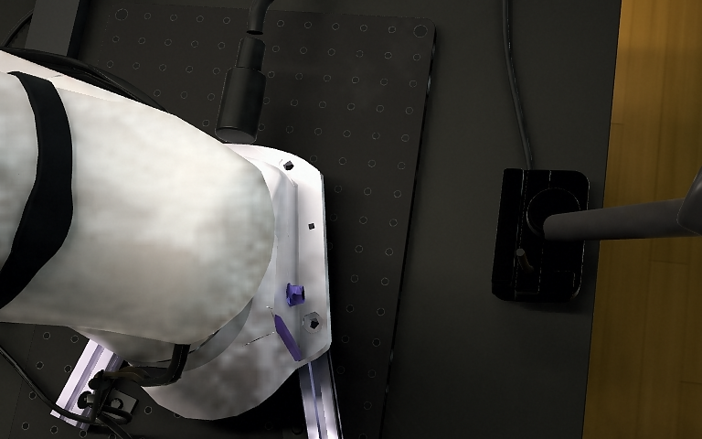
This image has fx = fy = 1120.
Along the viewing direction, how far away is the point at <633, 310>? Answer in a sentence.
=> In this image, the depth of the point at <633, 310> is roughly 169.0cm.
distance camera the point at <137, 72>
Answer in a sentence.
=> As far as I can tell, the point at <137, 72> is 101.4cm from the camera.
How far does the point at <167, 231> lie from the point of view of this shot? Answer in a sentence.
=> In camera coordinates, the point at <167, 231> has a depth of 49.3cm.
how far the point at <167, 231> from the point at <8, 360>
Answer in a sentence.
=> Measured in 3D, the distance from the point at <167, 231> to the point at <8, 360> is 49.2cm.
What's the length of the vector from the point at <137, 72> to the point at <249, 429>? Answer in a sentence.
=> The distance separating the point at <137, 72> and the point at <249, 429> is roughly 34.2cm.
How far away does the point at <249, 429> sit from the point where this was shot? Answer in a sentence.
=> The point at <249, 429> appears at a camera distance of 89.1cm.
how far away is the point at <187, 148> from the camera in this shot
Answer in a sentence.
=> The point at <187, 148> is at a depth of 51.6cm.
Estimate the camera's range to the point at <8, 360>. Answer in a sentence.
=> The point at <8, 360> sits 92.8cm from the camera.
